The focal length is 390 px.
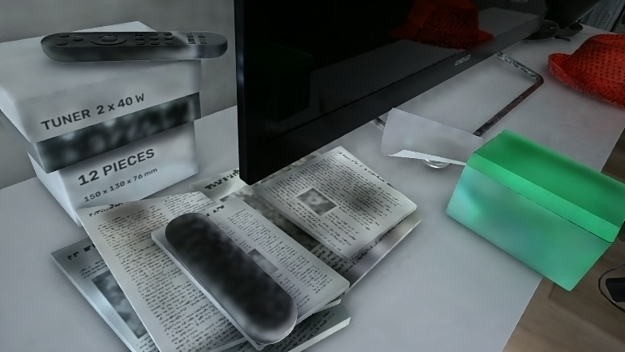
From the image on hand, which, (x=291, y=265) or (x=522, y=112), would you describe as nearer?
(x=291, y=265)

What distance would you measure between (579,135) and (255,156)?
0.560 meters

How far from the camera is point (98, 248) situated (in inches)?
12.88

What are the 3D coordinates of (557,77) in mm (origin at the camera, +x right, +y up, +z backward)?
(513, 207, -820)

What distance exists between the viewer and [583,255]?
35.4 cm

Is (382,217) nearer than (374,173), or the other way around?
(382,217)

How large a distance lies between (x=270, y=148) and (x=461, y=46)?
42.1cm

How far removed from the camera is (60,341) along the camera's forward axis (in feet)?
0.945

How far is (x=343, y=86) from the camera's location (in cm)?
42.5

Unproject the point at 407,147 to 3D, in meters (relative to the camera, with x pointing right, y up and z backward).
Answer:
(0.124, 0.038, -0.513)

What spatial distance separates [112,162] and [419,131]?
0.378m

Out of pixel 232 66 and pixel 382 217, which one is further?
pixel 232 66

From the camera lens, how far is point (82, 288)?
31.0cm

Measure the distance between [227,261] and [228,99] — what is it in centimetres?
37.7

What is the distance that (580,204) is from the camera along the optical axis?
1.142 feet

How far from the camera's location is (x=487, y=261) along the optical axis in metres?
0.397

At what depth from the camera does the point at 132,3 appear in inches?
17.27
